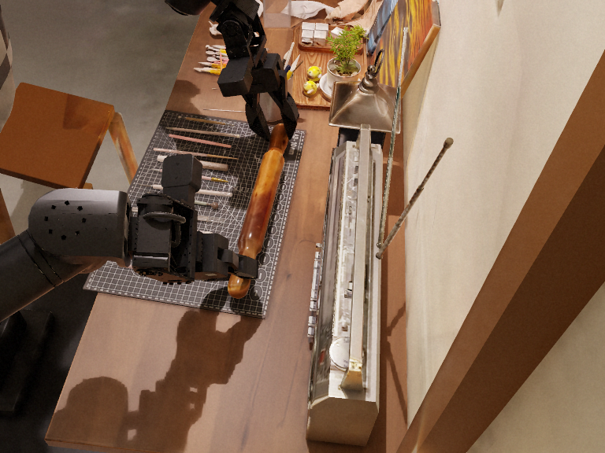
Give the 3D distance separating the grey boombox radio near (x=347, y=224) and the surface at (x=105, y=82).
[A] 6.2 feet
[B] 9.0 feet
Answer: A
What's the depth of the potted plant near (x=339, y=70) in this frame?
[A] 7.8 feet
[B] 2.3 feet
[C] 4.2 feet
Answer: C
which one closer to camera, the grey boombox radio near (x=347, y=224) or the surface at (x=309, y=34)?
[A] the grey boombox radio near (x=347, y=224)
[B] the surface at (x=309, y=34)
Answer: A
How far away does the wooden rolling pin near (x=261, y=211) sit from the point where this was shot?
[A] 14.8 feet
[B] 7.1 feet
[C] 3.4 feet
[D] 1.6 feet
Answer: C
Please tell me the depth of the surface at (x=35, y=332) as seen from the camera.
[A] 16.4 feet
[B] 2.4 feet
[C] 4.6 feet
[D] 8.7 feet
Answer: C
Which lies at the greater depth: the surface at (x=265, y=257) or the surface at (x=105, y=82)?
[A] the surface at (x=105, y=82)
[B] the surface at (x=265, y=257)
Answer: A
